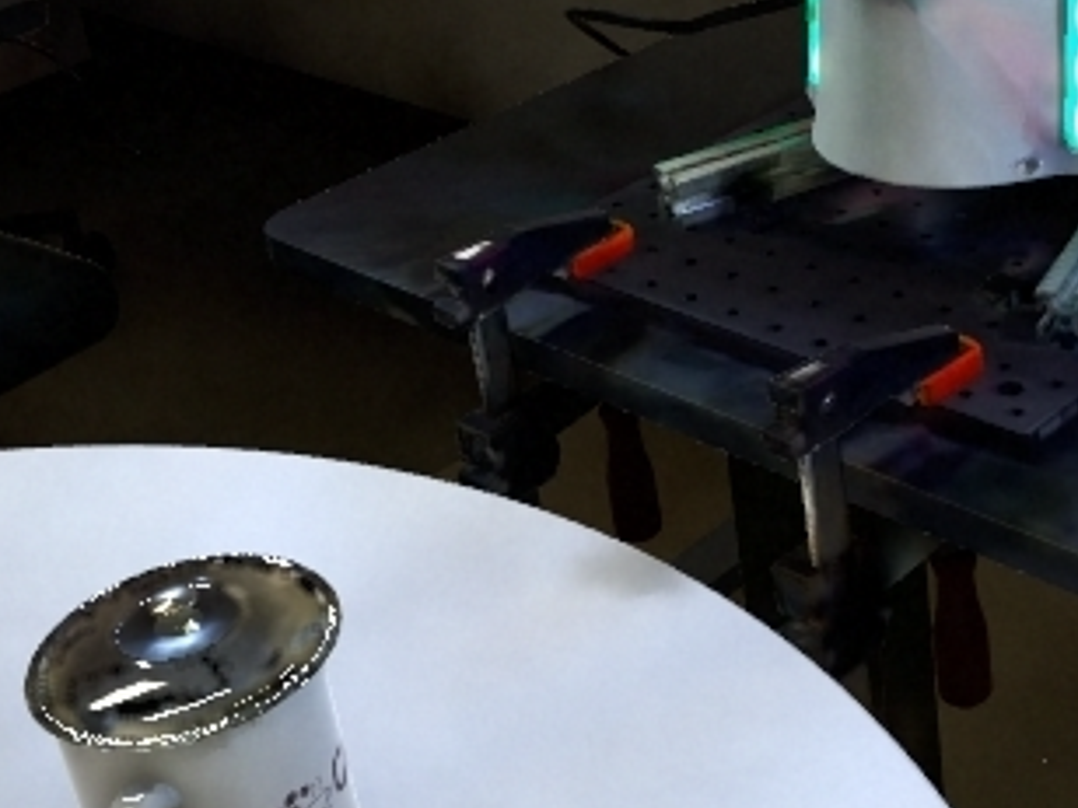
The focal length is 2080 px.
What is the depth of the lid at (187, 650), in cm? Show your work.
Physical span ~ 9.5 cm
Opposite edges: (28, 704), (339, 600)
Apparent span = sqrt((339 - 28)**2 + (704 - 600)**2) = 328 px
Distance from the camera = focal length * physical span / apparent span = 2080 * 9.5 / 328 = 60.2 cm
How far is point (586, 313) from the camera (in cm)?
93.6
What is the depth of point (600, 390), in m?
0.897
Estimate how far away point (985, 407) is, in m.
0.806
